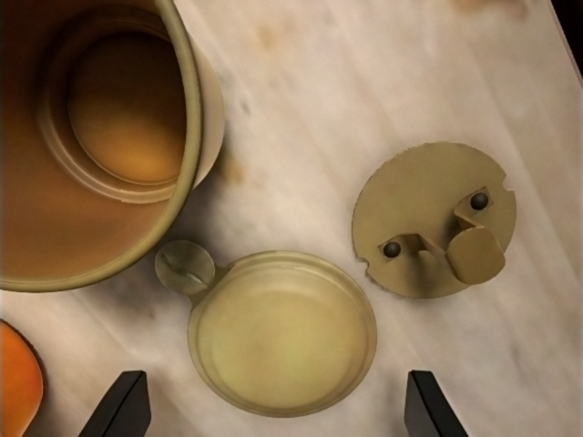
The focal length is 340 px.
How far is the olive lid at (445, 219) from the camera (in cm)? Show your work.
Actual span: about 5.8 cm
Opposite edges: (352, 219), (516, 219)
Span in pixels = 516 - 352 = 164 px
Depth = focal length * actual span / span in pixels = 340 * 5.8 / 164 = 12.0 cm
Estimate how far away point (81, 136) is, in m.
0.116
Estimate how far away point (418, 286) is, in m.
0.129
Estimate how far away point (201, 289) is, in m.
0.126
